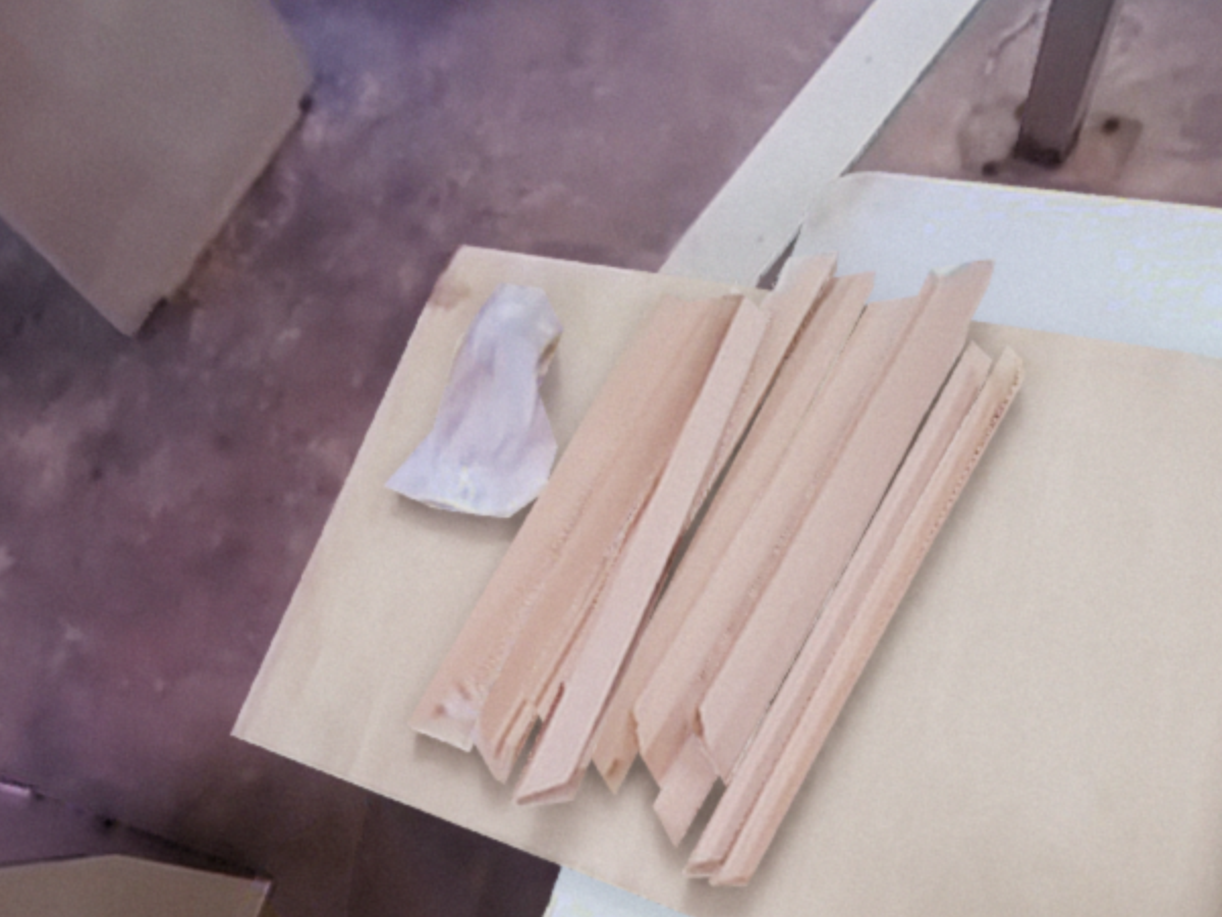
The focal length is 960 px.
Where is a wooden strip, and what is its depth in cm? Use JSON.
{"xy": [573, 718], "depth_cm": 43.9}
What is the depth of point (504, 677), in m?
0.475
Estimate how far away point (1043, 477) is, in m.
0.463
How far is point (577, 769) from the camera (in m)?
0.434
